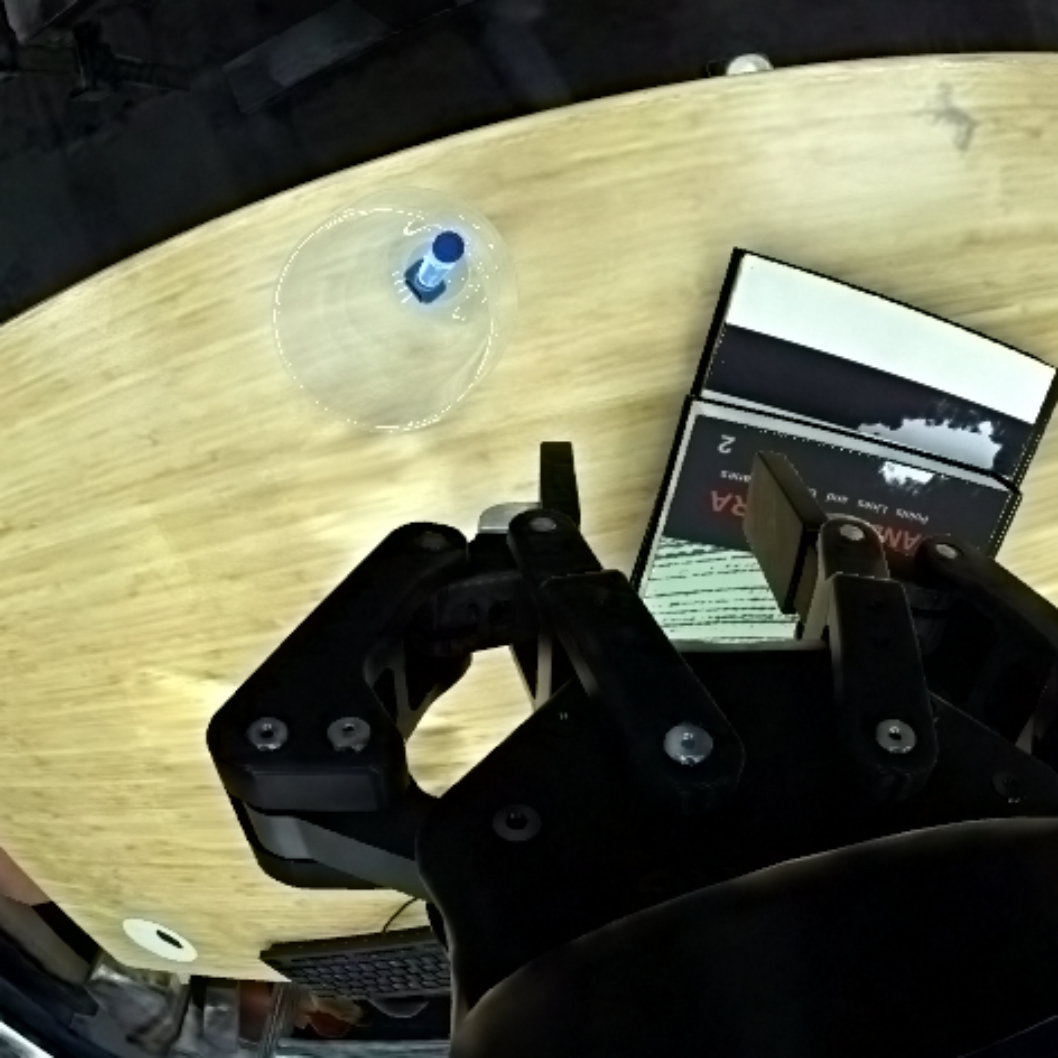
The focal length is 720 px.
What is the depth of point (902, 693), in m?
0.08
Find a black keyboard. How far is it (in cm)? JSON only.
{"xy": [350, 962], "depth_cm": 62.2}
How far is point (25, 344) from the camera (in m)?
0.36
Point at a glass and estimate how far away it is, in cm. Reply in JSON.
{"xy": [341, 276], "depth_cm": 28.2}
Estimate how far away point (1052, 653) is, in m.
0.10
